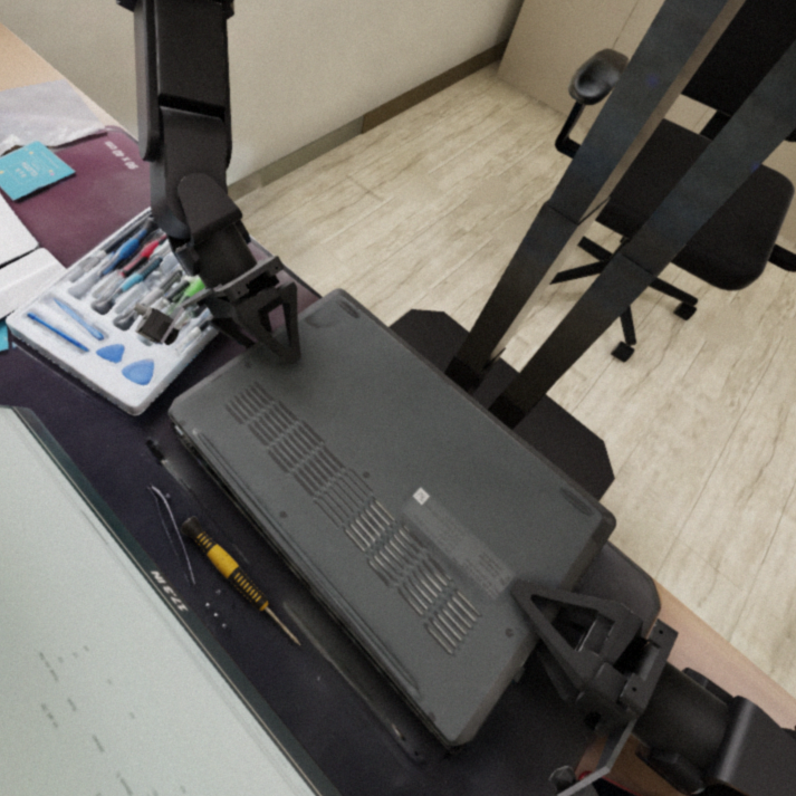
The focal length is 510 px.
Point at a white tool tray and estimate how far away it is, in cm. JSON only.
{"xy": [87, 289], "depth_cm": 60.9}
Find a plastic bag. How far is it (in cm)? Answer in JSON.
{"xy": [7, 113], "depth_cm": 78.5}
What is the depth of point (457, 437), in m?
0.49
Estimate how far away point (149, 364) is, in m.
0.55
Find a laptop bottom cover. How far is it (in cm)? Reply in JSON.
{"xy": [411, 495], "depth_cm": 45.8}
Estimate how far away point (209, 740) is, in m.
0.28
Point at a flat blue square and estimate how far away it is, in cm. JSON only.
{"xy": [20, 181], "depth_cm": 70.4}
